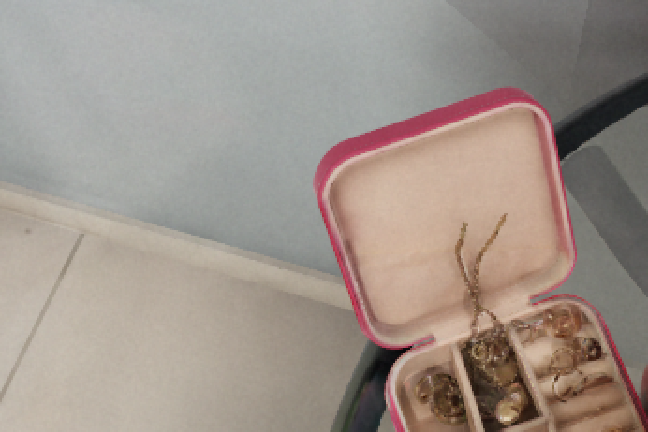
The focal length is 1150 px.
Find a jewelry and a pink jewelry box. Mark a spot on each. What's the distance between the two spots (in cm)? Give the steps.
Jewelry: pixel (454, 408), depth ≈ 55.6 cm
Pink jewelry box: pixel (427, 264), depth ≈ 55.2 cm
Offset across the image ≈ 7.1 cm
Depth offset = 55.6 − 55.2 = 0.4 cm
Straight-line distance = √(offset across the image² + depth offset²) = √(7.1² + 0.4²) = 7.1 cm
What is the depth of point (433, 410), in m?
0.564
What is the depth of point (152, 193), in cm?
127.9
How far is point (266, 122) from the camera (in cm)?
104.4
